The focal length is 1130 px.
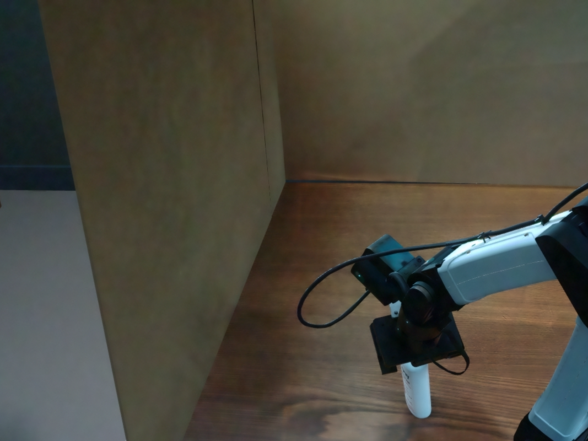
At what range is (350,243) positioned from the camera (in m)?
1.92

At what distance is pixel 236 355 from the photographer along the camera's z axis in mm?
1710

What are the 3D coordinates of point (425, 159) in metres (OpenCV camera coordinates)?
(0.234, -0.110, 2.020)

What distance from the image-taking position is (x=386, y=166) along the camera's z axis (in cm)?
204.9

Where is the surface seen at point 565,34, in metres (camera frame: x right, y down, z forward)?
(0.435, -0.298, 1.810)

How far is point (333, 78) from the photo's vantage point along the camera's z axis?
1.96 metres

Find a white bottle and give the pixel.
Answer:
(421, 407)

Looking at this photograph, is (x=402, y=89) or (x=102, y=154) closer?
(x=102, y=154)

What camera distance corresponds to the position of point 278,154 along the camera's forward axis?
80.06 inches

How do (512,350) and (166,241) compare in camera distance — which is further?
(512,350)

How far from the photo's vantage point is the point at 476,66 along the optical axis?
1882 mm

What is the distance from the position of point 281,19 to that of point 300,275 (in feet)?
1.43

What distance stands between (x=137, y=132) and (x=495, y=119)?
82.1 cm

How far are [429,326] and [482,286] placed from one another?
12.9 cm

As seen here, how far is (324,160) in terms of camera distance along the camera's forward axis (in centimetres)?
207.0

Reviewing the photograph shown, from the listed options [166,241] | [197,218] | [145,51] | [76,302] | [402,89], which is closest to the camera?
[145,51]

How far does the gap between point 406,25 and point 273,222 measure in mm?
417

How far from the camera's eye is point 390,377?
162.7 centimetres
